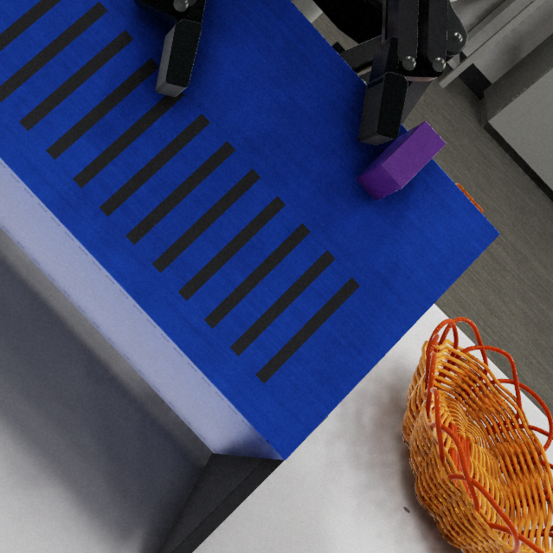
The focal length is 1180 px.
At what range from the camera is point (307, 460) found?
1.719ft

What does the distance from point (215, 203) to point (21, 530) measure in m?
0.118

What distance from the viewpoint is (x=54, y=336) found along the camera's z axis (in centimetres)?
43.7

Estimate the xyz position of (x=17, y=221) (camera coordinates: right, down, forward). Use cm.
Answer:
(-9.1, -1.9, 41.1)

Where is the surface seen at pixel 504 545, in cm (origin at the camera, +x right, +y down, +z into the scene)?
(10.5, 12.4, 55.0)

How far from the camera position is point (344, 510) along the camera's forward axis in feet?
1.710

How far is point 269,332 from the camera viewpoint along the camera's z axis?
37.7cm

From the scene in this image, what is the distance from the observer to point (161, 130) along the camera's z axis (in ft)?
1.229

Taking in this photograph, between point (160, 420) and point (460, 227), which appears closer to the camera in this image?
point (460, 227)

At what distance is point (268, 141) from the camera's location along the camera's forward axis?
0.385 metres

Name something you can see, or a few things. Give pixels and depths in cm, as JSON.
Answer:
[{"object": "orange basket", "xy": [453, 512], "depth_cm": 55.7}]

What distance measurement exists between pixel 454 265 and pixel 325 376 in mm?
59

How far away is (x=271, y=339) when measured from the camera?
1.237 ft

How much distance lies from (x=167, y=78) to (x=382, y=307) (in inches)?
4.06

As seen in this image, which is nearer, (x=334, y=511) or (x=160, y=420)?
(x=160, y=420)

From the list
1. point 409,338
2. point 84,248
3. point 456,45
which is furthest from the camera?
point 409,338

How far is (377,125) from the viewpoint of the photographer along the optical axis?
0.374 meters

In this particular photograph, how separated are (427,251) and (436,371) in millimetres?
276
